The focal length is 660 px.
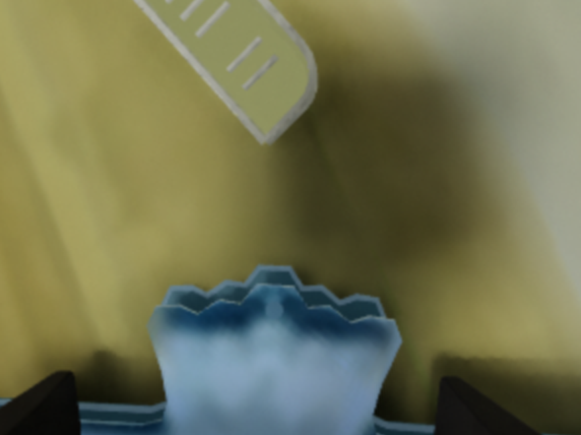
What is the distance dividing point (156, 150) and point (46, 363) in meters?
0.046

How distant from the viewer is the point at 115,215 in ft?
0.412

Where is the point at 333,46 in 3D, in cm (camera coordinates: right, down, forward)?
(0.8, -3.3, 12.6)

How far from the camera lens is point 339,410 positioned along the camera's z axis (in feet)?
0.377

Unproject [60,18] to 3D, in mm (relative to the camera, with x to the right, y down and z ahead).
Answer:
(-46, -39, 124)

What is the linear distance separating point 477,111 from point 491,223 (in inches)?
0.84

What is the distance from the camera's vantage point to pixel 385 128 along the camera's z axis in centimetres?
12.7

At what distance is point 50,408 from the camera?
0.323 ft

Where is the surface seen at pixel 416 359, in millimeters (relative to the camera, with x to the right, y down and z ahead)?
(23, 26, 128)

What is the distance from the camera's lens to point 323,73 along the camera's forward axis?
0.126 m

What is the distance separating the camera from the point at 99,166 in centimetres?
12.5

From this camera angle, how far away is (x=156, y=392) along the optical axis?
0.416ft

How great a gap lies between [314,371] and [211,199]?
3.7 cm

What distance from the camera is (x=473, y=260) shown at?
12.8 centimetres

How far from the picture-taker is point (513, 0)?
0.127 metres
